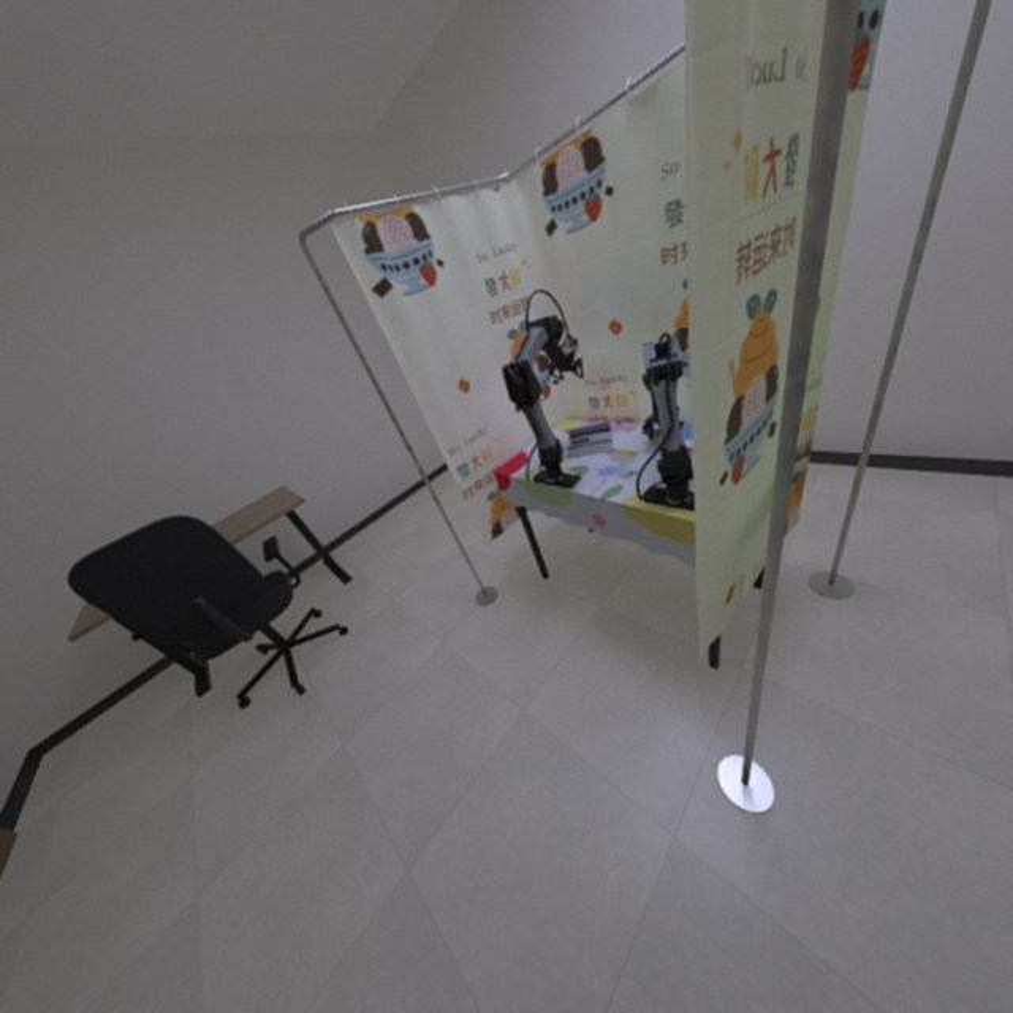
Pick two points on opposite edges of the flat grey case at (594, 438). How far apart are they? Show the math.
Real size: about 18.7 cm
Edge pixels: (568, 443), (610, 436)
Size in pixels = sqrt((610 - 568)^2 + (443 - 436)^2) = 43 px
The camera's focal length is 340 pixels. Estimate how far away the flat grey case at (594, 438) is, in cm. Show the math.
Distance from the camera = focal length * real size / size in pixels = 340 * 18.7 / 43 = 147.9 cm
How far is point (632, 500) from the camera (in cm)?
109.0
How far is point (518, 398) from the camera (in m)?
1.111
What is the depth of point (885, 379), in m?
0.957
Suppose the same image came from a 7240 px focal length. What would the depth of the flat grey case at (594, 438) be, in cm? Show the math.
Distance from the camera = focal length * real size / size in pixels = 7240 * 18.7 / 43 = 3148.6 cm
